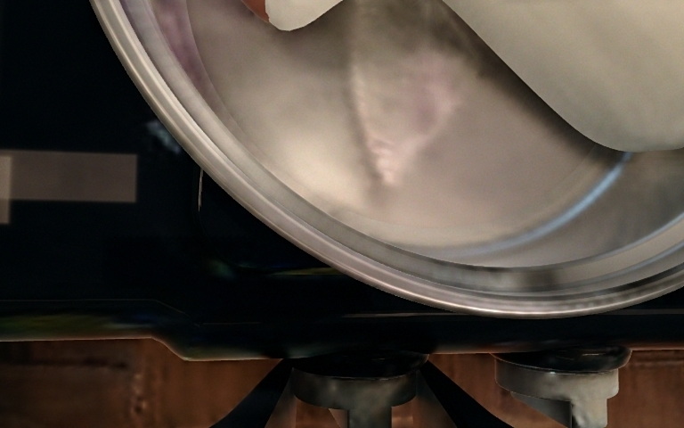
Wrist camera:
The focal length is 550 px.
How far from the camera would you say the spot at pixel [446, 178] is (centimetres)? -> Somewhere near 8.8 centimetres.
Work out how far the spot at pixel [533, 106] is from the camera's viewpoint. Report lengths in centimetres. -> I'd say 9.3 centimetres.
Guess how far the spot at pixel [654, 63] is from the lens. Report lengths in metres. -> It's 0.066 metres away.
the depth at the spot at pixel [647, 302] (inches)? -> 4.4 inches, roughly.
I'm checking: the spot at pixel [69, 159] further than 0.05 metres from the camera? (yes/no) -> Yes.
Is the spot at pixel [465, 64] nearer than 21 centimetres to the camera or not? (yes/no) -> Yes.
